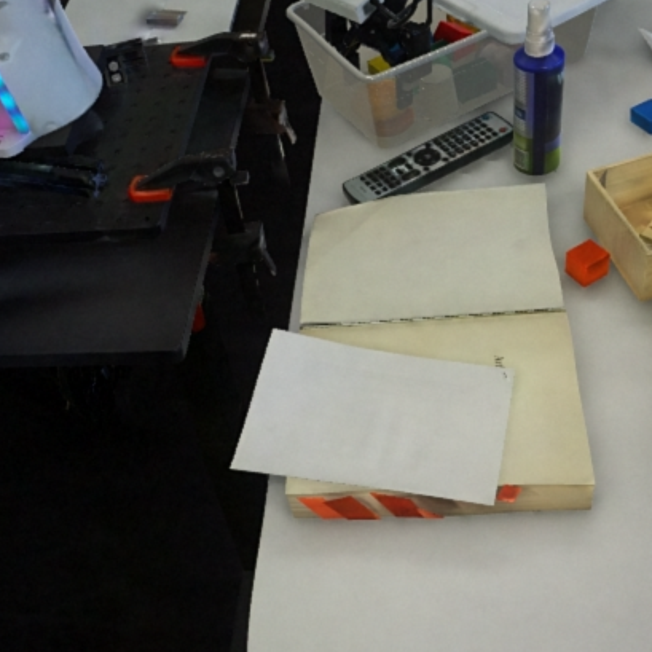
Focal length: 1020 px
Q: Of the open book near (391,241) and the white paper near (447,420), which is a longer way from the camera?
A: The open book.
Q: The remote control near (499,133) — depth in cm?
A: 114.0cm.
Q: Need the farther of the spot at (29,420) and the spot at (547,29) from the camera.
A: The spot at (29,420).
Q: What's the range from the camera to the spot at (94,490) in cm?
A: 183.7cm.
